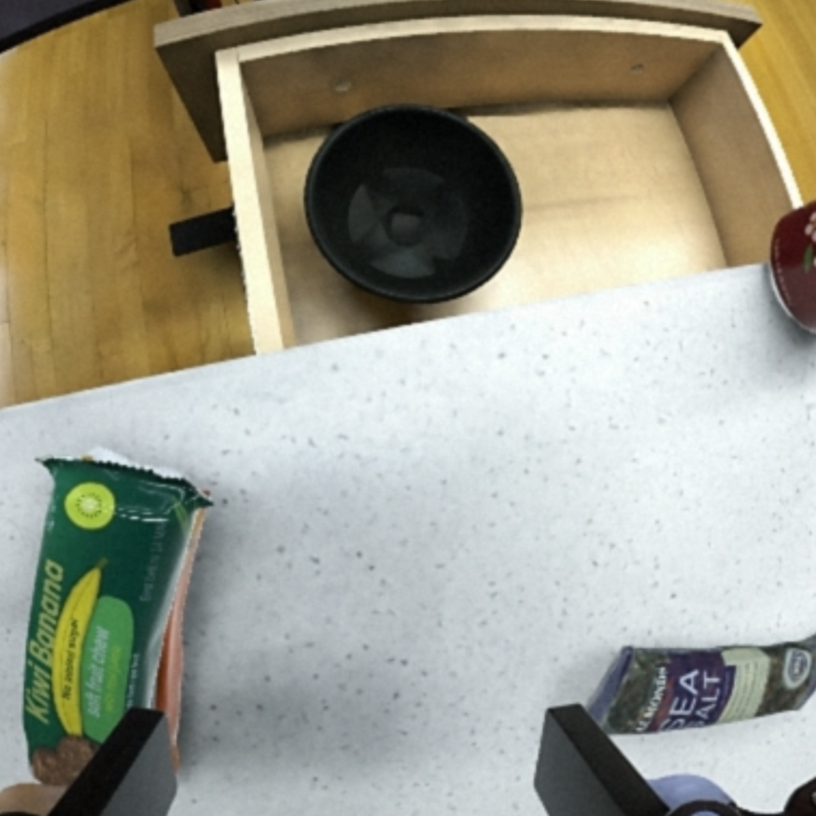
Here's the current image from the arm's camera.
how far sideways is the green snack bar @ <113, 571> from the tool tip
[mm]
Left by 64 mm.
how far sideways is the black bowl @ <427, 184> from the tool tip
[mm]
Right by 52 mm.
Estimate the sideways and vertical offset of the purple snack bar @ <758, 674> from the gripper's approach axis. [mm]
Right by 176 mm, then down by 52 mm.
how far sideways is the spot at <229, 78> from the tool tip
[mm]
Left by 66 mm.
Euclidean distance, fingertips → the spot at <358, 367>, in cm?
11.9 cm.
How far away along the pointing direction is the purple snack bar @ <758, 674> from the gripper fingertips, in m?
0.067 m.
